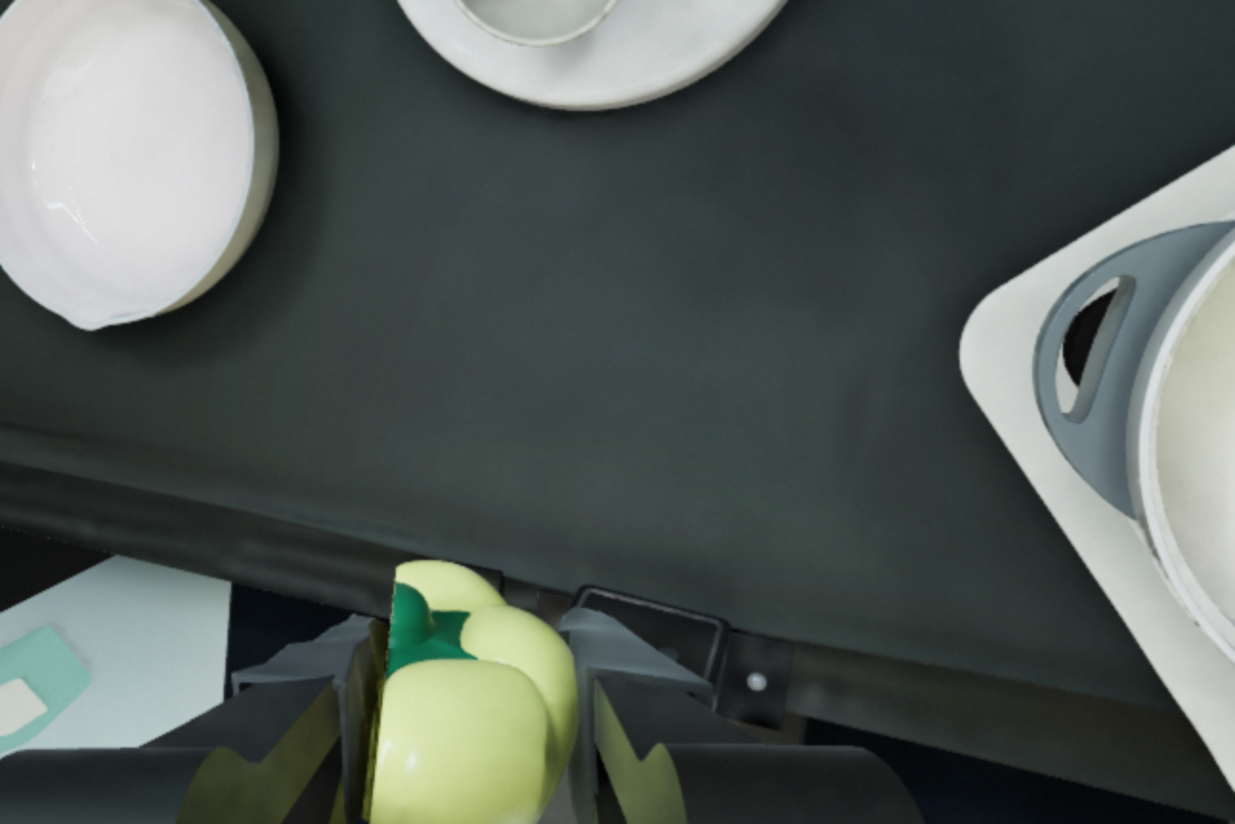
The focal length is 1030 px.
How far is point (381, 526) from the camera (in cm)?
35.2
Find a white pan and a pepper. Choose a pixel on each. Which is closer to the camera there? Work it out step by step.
White pan: pixel (142, 205), depth ≈ 36.7 cm
Pepper: pixel (498, 756), depth ≈ 11.7 cm
Comparison: 11.7 < 36.7
Closer: pepper
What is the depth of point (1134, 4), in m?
0.27
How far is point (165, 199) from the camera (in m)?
0.36
